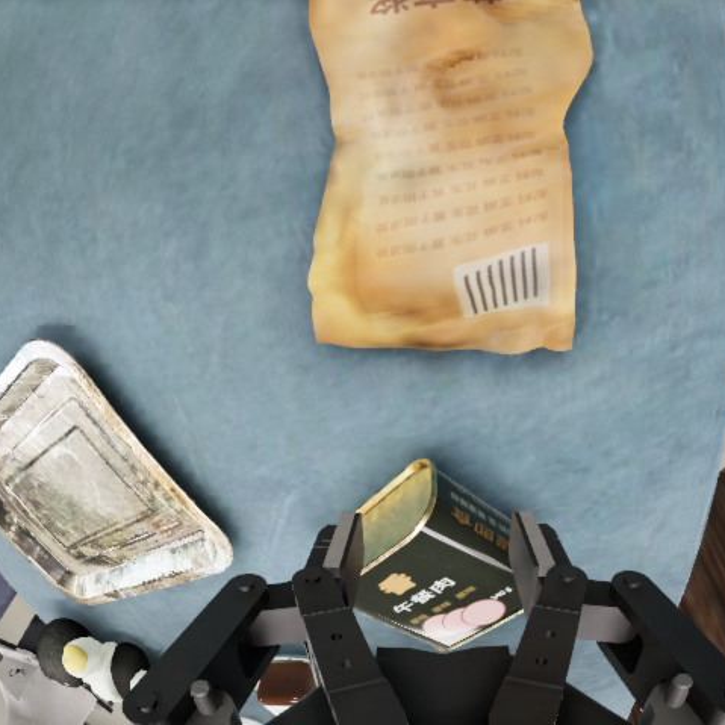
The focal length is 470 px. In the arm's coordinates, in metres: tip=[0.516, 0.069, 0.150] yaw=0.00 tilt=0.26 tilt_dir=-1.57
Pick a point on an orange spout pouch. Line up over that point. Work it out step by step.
Orange spout pouch: pixel (447, 203)
Spot straight below the gripper: (434, 418)
Gap right in the picture ≈ 0.004 m
Gap up in the picture ≈ 0.107 m
Picture right, in the arm's axes = (cos(yaw), sin(yaw)) = (cos(0.00), sin(0.00)) = (1.000, 0.000)
Picture up, in the arm's axes = (-sin(yaw), cos(yaw)) = (0.000, 1.000)
Move = gap right · picture right + gap up · picture up = 0.004 · (1.000, 0.000) + 0.107 · (0.000, 1.000) = (0.004, 0.107) m
New position = tip + move = (0.516, 0.069) + (0.004, 0.107) = (0.520, 0.176) m
Distance to move = √(0.004² + 0.107²) = 0.107 m
Lined up to begin with (within 0.02 m)? 0.107 ≥ 0.02, so no
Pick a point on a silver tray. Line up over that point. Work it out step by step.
Silver tray: pixel (70, 444)
Spot straight below the gripper: (434, 418)
Gap right in the picture ≈ -0.241 m
Gap up in the picture ≈ -0.028 m
Picture right, in the arm's axes = (cos(yaw), sin(yaw)) = (cos(0.00), sin(0.00)) = (1.000, 0.000)
Picture up, in the arm's axes = (-sin(yaw), cos(yaw)) = (0.000, 1.000)
Move = gap right · picture right + gap up · picture up = -0.241 · (1.000, 0.000) + (-0.028) · (0.000, 1.000) = (-0.241, -0.028) m
New position = tip + move = (0.516, 0.069) + (-0.241, -0.028) = (0.275, 0.041) m
Distance to move = √((-0.241)² + (-0.028)²) = 0.243 m
Lined up to begin with (within 0.02 m)? 0.243 ≥ 0.02, so no
